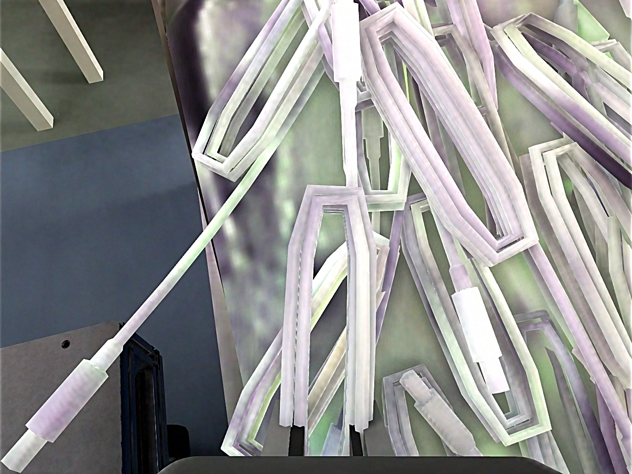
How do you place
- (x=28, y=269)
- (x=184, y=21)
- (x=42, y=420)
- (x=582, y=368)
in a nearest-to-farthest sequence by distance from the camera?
(x=42, y=420) → (x=582, y=368) → (x=184, y=21) → (x=28, y=269)

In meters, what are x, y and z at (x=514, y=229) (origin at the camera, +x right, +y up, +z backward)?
(0.049, 0.002, -0.114)

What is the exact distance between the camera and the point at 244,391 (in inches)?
4.79

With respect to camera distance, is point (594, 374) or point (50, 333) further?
point (50, 333)

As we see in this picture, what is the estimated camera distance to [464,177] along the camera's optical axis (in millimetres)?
144

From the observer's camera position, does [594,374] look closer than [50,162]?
Yes

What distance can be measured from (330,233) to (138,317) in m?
0.06

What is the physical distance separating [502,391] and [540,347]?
3.4cm

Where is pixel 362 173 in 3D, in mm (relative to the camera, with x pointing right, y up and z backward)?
(13, 18, -130)

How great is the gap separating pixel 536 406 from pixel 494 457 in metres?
0.11

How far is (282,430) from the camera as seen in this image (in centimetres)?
9.6

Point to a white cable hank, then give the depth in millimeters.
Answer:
[298, 354], 100 millimeters

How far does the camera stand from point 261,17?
153 millimetres

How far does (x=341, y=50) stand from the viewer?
0.11m

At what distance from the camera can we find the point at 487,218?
135 mm

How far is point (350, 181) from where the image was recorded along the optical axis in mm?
114

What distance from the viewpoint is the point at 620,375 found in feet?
0.37
